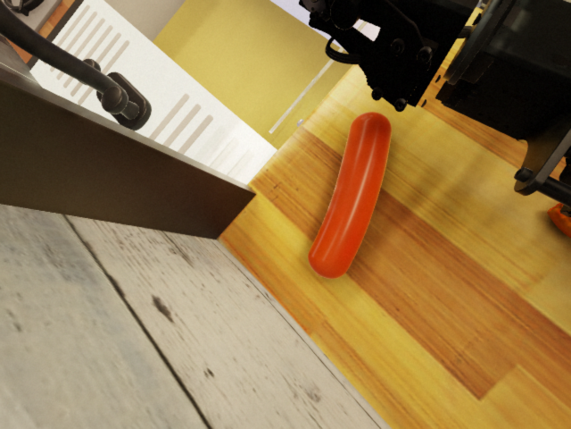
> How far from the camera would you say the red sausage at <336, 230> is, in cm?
Approx. 17.2 centimeters.
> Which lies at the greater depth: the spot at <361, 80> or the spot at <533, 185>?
The spot at <361, 80>.
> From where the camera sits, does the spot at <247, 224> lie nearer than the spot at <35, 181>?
Nope.
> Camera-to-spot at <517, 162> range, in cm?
Approx. 17.4 centimeters.
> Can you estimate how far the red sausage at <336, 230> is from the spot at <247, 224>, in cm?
Approx. 7.8 centimeters.
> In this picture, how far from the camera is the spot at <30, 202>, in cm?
Approx. 10.5 centimeters.
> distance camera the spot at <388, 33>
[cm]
Approx. 11.8 centimeters.
